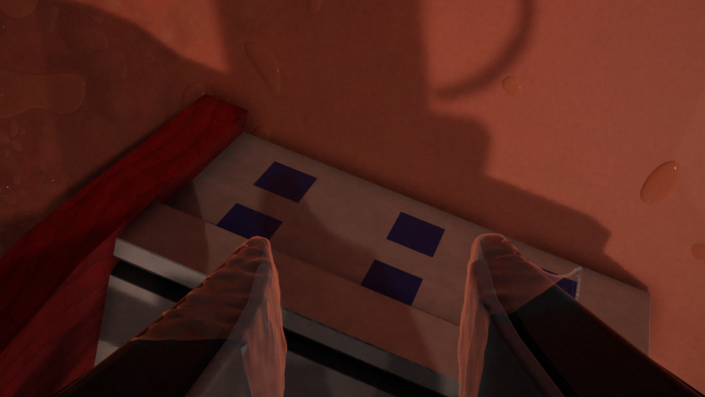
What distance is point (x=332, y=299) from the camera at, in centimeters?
about 21 cm
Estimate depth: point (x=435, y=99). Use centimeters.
about 25 cm
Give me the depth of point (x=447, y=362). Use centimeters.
about 20 cm
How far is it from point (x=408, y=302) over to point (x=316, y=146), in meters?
about 0.07 m
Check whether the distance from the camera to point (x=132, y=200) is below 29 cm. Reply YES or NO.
YES
